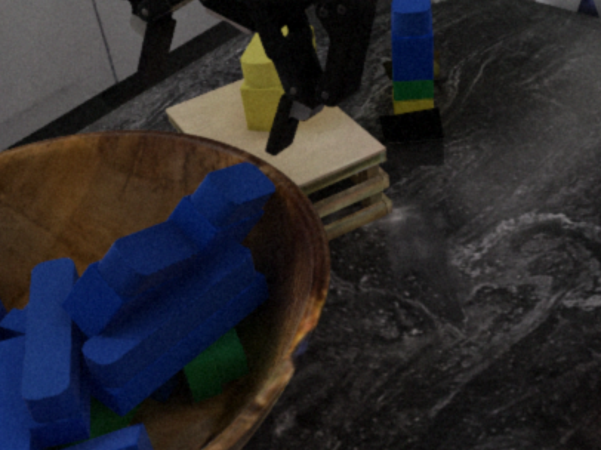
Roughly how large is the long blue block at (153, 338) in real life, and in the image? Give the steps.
Physical size ≈ 12.7 cm
Edges: (90, 390), (252, 260)
Size in pixels = √((252 − 90)² + (390 − 260)²) = 208 px
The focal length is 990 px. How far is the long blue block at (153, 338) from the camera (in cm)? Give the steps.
Distance = focal length × physical size / size in pixels = 990 × 12.7 / 208 = 60.4 cm
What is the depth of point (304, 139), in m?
0.74
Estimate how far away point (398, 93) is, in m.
0.79
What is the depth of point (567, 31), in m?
0.91
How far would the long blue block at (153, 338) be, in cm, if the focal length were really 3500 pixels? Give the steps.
Distance = focal length × physical size / size in pixels = 3500 × 12.7 / 208 = 213.7 cm
